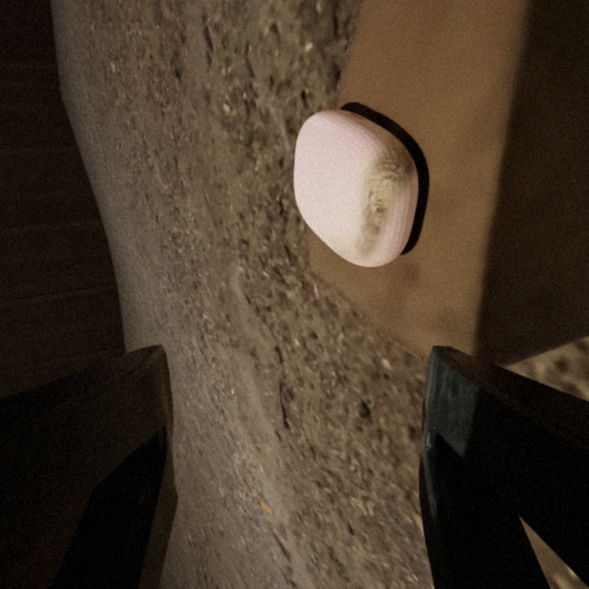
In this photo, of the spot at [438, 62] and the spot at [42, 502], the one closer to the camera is the spot at [42, 502].
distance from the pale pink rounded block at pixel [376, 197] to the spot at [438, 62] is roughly 4.2 cm
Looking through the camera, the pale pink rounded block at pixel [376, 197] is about 16.0 cm away.
